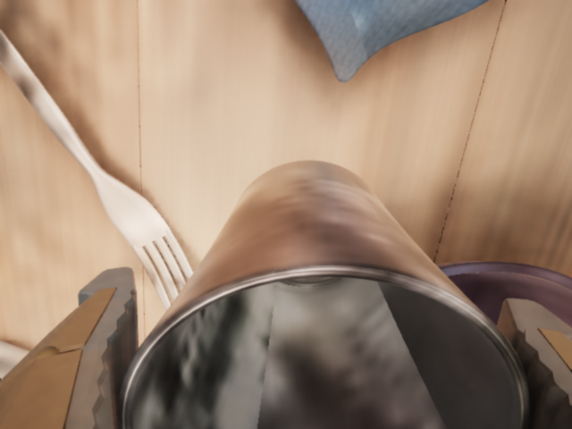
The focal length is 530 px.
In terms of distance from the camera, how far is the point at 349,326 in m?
0.150

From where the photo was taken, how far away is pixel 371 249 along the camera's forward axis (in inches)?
3.34

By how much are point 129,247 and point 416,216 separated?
0.480 feet

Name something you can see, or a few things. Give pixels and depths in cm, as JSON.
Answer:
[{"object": "fork", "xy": [138, 233], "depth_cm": 26.4}]

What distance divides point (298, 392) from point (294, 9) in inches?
6.08

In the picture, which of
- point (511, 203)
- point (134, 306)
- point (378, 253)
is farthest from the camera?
point (511, 203)

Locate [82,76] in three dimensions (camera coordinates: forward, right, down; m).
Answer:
(0.231, -0.089, -0.060)

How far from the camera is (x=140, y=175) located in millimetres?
253

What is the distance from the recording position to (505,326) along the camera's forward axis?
106 mm

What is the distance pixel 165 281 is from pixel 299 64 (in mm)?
126

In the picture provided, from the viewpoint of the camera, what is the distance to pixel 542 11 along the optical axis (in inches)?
8.63

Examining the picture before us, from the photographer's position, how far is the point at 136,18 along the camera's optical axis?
0.220m

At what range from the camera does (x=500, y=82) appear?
0.233 m

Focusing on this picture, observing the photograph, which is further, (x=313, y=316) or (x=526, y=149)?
(x=526, y=149)

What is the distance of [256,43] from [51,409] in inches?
7.27

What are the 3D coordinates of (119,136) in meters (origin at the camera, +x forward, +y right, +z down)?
(0.244, -0.077, -0.036)

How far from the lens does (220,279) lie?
0.267 ft

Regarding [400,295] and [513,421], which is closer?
[513,421]
